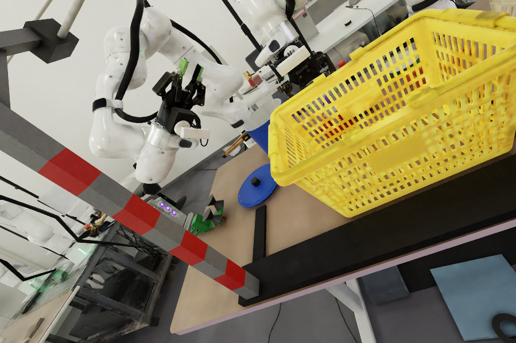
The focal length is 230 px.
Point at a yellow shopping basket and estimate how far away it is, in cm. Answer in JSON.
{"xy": [507, 30], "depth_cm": 27.5}
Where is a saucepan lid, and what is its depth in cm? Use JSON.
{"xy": [257, 183], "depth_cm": 69.5}
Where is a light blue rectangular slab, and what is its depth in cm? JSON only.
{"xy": [472, 298], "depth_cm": 87.7}
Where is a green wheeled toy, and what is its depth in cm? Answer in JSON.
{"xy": [204, 222], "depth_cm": 72.1}
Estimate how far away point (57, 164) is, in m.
0.274
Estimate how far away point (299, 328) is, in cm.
120.5
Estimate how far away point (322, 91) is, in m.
0.510
